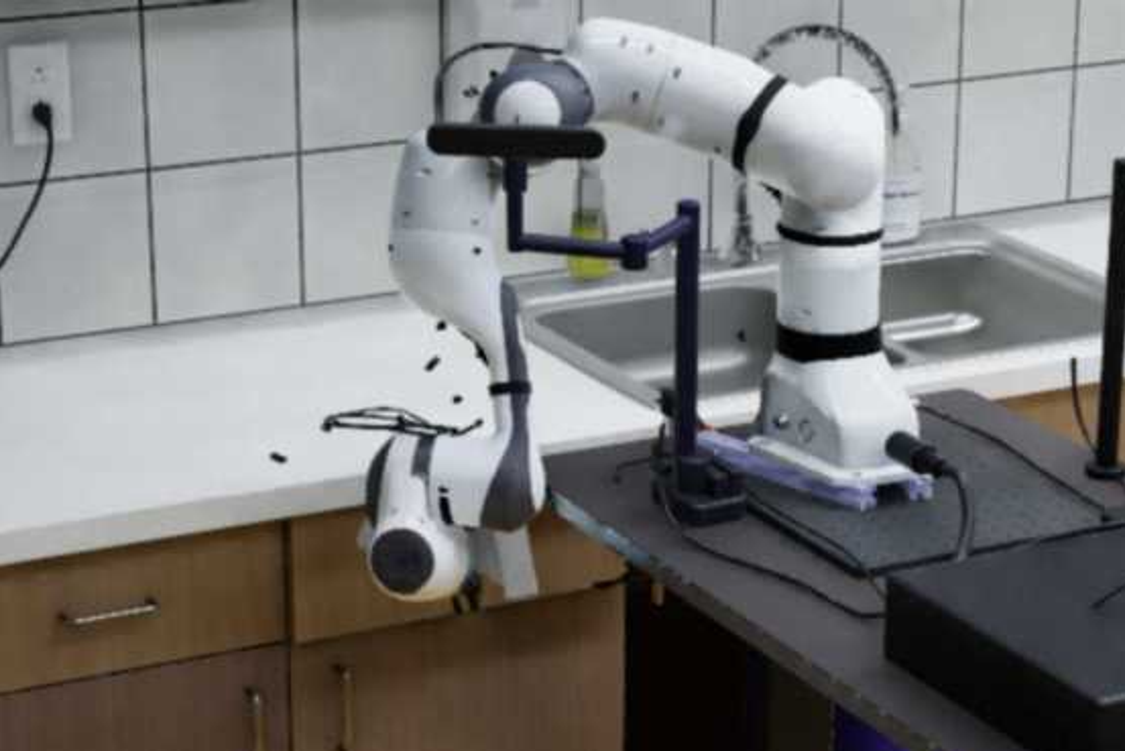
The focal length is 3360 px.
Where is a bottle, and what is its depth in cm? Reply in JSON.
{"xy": [588, 210], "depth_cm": 445.4}
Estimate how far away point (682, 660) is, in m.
4.584
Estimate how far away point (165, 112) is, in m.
4.159
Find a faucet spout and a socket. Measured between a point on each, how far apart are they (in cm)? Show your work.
Faucet spout: pixel (806, 33), depth ≈ 444.5 cm
Socket: pixel (17, 80), depth ≈ 404.1 cm
Offset in the image plane ≈ 96.1 cm
Depth offset = 444.5 - 404.1 = 40.4 cm
Total distance = sqrt(offset in the image plane^2 + depth offset^2) = sqrt(96.1^2 + 40.4^2) = 104.2 cm
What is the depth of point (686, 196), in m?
4.592
